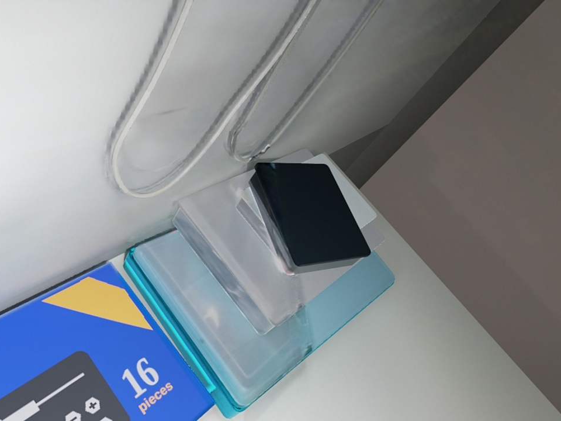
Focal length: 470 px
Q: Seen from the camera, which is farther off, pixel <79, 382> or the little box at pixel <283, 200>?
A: The little box at pixel <283, 200> lies farther out.
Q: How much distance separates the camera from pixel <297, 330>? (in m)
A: Depth: 0.457 m.
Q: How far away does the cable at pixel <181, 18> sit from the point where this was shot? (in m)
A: Approximately 0.208 m.
